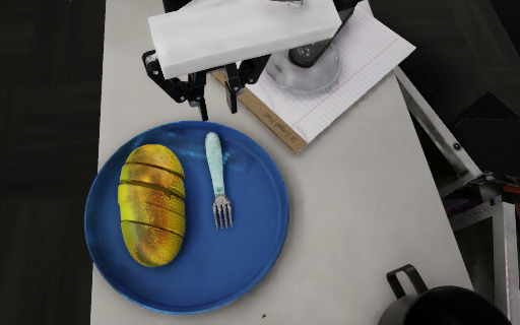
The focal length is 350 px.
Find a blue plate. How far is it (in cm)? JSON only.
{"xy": [211, 259], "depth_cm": 42.9}
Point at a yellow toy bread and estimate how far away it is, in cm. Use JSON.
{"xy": [150, 210], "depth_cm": 41.2}
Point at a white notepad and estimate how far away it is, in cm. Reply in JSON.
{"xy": [361, 70], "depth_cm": 57.1}
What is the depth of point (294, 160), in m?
0.50
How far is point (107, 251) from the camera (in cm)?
42.2
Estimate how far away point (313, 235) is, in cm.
45.7
